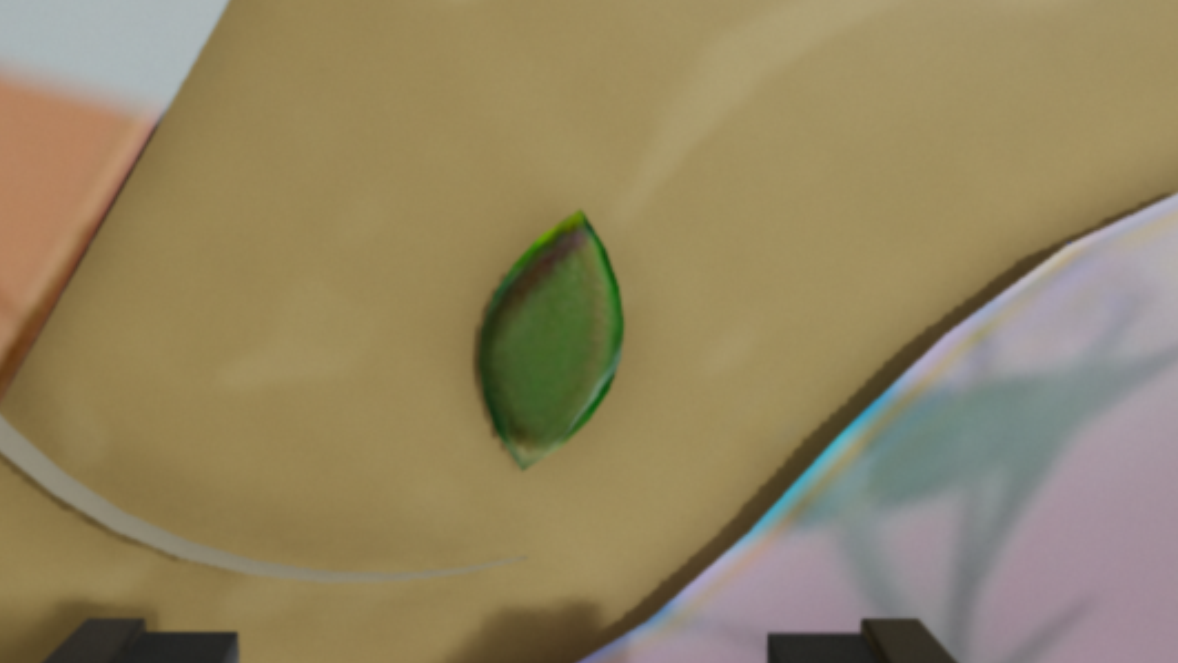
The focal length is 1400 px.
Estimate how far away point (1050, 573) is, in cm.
16.9
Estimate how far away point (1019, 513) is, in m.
0.168
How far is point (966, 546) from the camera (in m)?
0.169
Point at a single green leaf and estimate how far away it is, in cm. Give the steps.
Position in the image: (526, 369)
Edges: (481, 384), (621, 296)
Span in pixels = √((621 - 481)² + (384 - 296)²) = 165 px
Real span ≈ 2.0 cm
Distance = focal length × real span / span in pixels = 1400 × 2.0 / 165 = 17.0 cm
